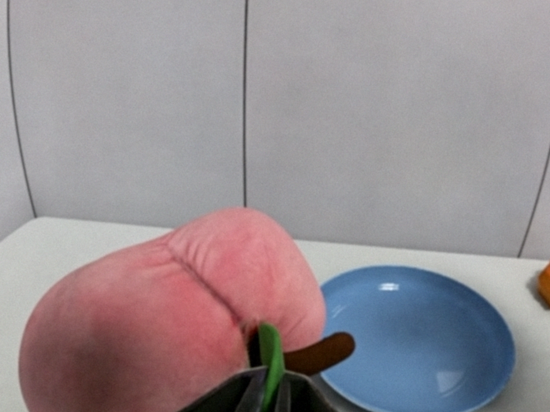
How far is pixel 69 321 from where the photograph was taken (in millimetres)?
86

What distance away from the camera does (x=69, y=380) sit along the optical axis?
7.7 centimetres

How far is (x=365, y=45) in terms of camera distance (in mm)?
377

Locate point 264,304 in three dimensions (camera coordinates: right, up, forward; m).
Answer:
(-0.003, -0.030, 0.107)

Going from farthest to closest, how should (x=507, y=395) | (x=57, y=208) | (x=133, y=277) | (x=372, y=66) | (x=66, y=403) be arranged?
(x=57, y=208) → (x=372, y=66) → (x=507, y=395) → (x=133, y=277) → (x=66, y=403)

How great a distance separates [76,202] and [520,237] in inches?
26.99

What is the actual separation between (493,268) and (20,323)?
1.917 feet

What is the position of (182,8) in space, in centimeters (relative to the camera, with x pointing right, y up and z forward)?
(-11.6, 24.4, 39.1)

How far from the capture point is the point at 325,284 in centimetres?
34.8

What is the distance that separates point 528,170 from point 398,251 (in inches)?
8.36

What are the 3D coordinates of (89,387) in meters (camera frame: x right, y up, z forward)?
(-0.049, -0.046, 0.076)

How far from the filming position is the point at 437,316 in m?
0.33

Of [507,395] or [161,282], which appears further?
[507,395]

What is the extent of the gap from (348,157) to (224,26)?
22.1 cm

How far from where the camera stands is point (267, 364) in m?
0.09

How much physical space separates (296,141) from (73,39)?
0.35 meters

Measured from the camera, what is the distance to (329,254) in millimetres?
454

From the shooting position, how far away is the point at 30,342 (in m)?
0.09

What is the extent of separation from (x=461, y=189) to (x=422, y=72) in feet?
0.52

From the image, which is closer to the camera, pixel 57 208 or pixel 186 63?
pixel 186 63

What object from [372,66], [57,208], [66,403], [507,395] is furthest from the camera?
[57,208]

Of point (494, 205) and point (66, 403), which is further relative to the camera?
point (494, 205)

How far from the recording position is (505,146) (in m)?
0.39
